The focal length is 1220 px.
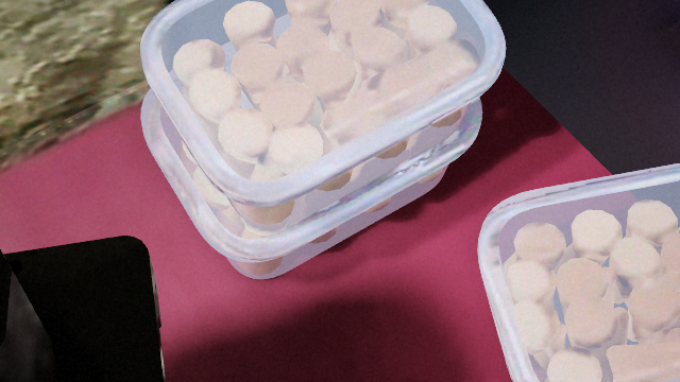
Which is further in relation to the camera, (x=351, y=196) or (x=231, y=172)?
(x=351, y=196)

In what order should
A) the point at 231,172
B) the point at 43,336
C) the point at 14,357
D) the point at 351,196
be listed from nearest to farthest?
the point at 14,357 → the point at 43,336 → the point at 231,172 → the point at 351,196

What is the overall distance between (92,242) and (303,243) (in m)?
0.150

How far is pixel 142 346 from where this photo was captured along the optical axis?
27.2 centimetres

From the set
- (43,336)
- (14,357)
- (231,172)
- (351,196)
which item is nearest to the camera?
(14,357)

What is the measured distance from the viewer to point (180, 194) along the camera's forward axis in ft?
1.415

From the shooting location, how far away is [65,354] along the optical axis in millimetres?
271

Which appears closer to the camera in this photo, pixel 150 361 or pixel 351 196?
pixel 150 361

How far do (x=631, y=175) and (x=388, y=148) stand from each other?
3.91 inches

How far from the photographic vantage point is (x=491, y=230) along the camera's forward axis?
0.429m

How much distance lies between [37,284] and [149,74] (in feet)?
0.462

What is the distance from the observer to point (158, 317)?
0.284 meters

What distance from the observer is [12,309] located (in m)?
0.230

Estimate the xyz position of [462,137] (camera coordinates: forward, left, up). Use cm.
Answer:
(44.8, -4.5, 2.0)

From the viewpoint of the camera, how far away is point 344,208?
431 mm

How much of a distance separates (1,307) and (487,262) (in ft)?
0.743

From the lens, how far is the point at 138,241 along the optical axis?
285 mm

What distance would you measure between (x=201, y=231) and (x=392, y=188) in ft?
0.228

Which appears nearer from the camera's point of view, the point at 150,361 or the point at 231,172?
the point at 150,361

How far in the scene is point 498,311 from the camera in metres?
0.414

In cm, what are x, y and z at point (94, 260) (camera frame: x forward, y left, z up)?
(28.2, 5.7, -1.6)

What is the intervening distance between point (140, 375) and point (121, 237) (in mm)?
35

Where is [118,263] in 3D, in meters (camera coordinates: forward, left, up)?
(0.282, 0.051, -0.017)
